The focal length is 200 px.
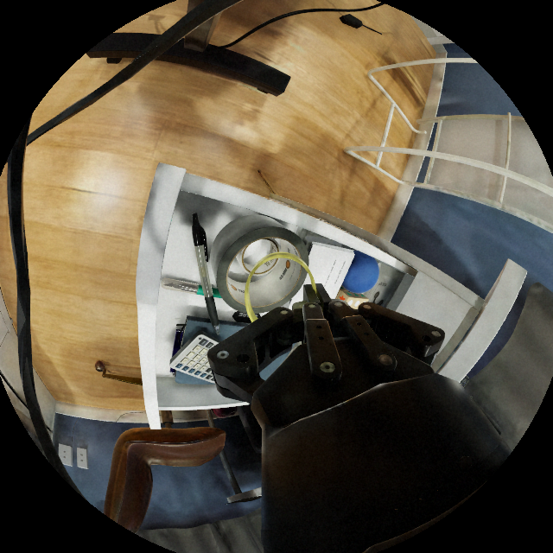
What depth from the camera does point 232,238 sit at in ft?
0.571

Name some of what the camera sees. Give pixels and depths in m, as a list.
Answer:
- brown office chair (165,442): 0.406 m
- blue ball (369,270): 0.258 m
- yellow wristband (263,260): 0.149 m
- pen (212,314): 0.219 m

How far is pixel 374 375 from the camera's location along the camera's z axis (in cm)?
6.8

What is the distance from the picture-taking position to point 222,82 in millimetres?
426

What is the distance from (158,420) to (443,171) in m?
1.306

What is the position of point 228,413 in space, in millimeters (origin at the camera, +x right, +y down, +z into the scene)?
(-313, 895, 1089)

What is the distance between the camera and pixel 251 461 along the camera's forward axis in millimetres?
975

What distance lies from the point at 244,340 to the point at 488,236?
3.605 ft

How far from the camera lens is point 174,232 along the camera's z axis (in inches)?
7.34

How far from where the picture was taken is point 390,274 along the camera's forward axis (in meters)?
0.325

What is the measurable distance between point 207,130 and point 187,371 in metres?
0.663

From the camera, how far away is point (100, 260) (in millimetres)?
537

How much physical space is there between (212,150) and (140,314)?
611mm

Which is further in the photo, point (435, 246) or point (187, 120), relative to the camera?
point (435, 246)

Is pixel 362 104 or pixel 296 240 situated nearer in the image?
pixel 296 240

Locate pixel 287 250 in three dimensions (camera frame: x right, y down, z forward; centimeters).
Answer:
(1.2, -3.0, 23.3)

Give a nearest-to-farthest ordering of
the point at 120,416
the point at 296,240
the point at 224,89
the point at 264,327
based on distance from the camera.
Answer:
1. the point at 264,327
2. the point at 296,240
3. the point at 224,89
4. the point at 120,416

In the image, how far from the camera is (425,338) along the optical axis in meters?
0.084
